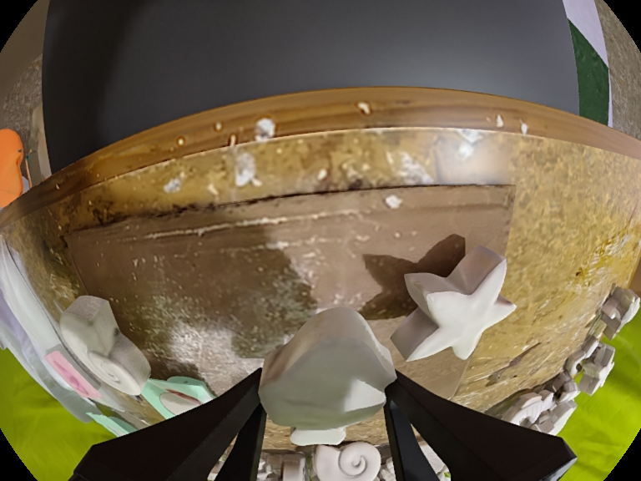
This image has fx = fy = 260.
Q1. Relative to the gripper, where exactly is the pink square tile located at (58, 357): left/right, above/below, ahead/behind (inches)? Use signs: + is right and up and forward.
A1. [-12.4, -3.7, +2.1]

